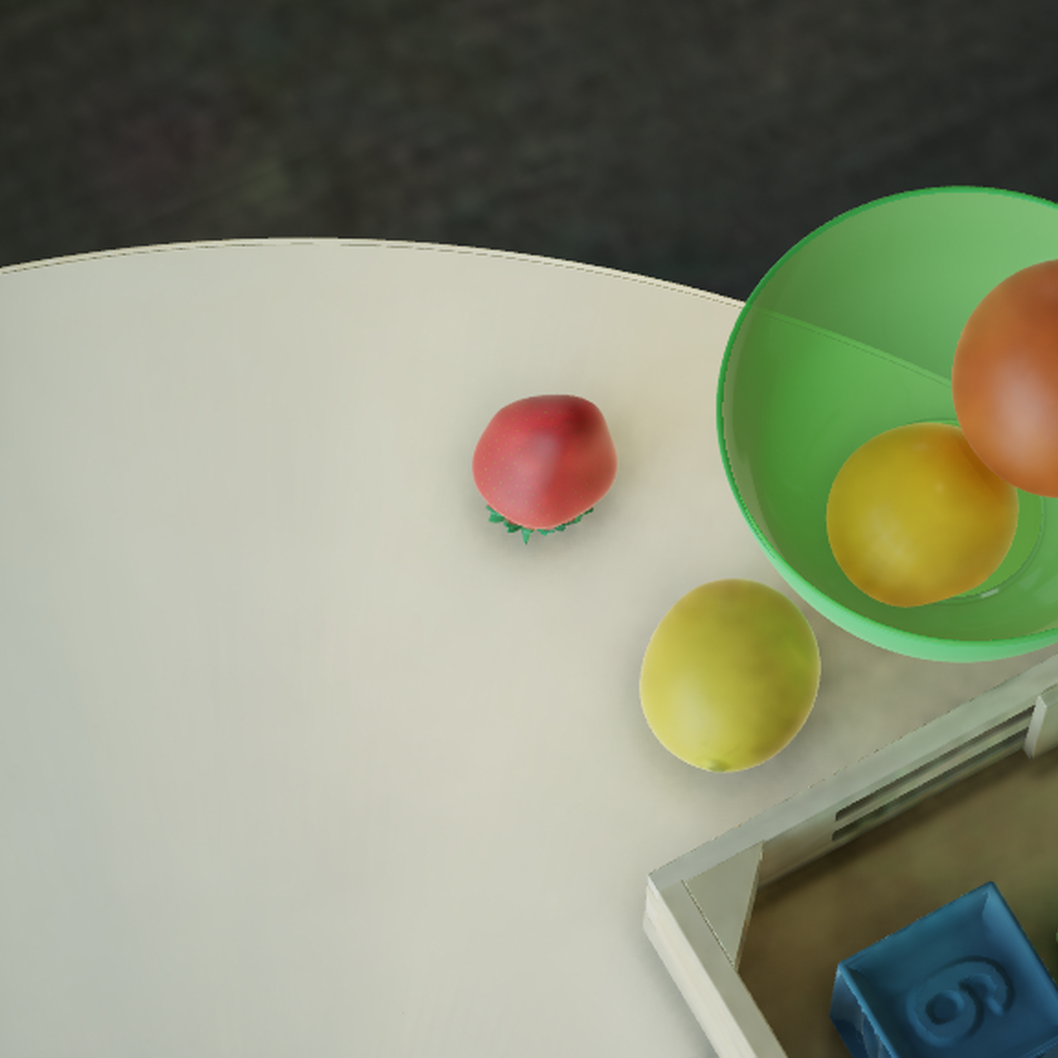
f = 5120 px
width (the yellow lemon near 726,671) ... 5 cm
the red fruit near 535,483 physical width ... 4 cm
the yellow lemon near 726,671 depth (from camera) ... 156 cm
